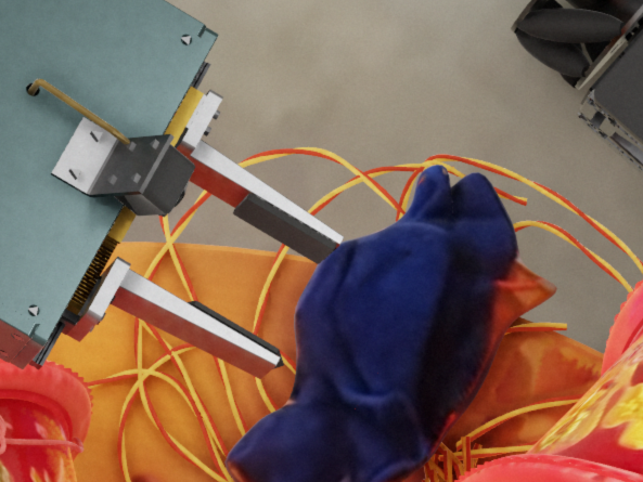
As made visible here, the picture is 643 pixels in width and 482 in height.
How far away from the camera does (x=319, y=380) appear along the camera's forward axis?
6.582 ft

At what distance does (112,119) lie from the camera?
1.42 m

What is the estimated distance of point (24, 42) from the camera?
1.42m

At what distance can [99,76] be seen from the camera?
4.676ft

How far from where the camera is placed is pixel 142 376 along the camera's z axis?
2.05 metres

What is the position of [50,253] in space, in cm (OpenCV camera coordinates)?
(-10.5, 0.5, 140.0)

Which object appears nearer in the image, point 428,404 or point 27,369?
point 27,369

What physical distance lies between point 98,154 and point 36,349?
0.08 metres

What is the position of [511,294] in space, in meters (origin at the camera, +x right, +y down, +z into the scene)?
(0.107, 0.030, 2.024)

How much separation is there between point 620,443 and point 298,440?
1.198 feet

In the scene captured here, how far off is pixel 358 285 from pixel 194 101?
572mm

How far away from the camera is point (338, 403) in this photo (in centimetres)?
200.8

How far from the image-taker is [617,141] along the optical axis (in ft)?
8.60

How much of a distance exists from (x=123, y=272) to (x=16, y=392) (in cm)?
42.0

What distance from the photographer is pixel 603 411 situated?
1.70 m

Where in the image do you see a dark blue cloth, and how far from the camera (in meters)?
(322, 450), 1.996 meters

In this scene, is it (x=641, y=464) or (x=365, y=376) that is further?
(x=365, y=376)

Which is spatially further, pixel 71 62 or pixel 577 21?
pixel 577 21
